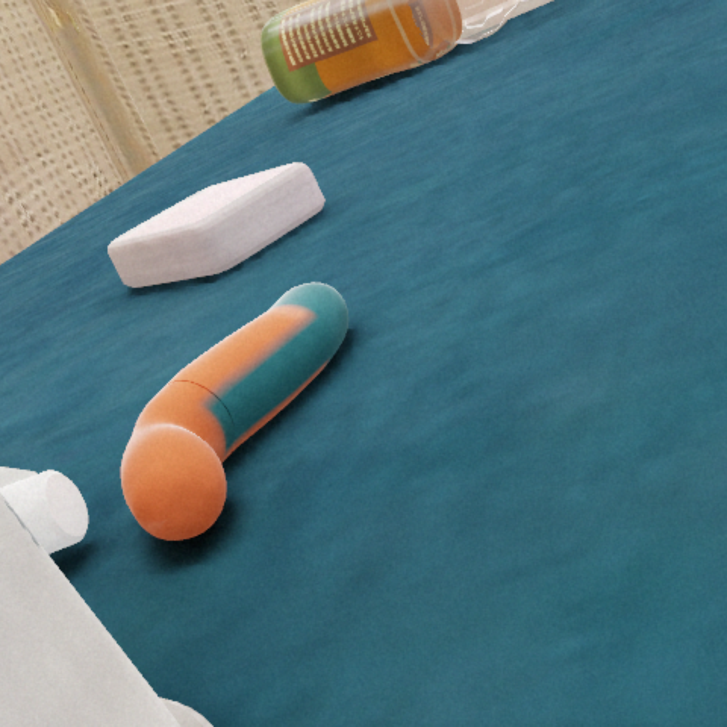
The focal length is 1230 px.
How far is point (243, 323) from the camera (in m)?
0.342
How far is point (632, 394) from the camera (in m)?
0.187
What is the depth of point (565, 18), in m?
0.668
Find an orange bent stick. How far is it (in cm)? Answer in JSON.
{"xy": [279, 359], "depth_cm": 25.1}
